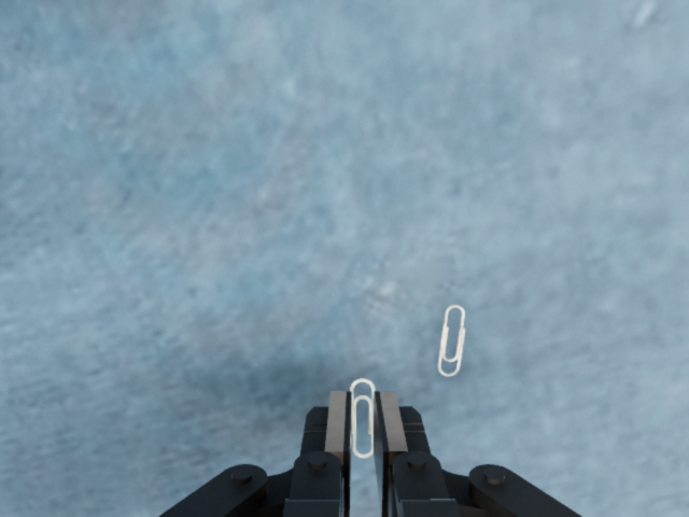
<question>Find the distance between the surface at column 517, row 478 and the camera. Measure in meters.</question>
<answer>~0.157 meters</answer>
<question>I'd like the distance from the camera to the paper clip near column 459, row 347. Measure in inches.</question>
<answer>~9.3 inches</answer>
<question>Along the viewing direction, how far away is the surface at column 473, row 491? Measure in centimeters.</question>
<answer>~15.5 centimeters</answer>
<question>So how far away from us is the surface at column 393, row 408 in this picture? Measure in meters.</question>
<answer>~0.192 meters</answer>
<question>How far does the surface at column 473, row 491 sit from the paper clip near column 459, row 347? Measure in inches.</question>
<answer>~3.3 inches</answer>
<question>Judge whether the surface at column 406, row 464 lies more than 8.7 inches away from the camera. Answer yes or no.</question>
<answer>no</answer>
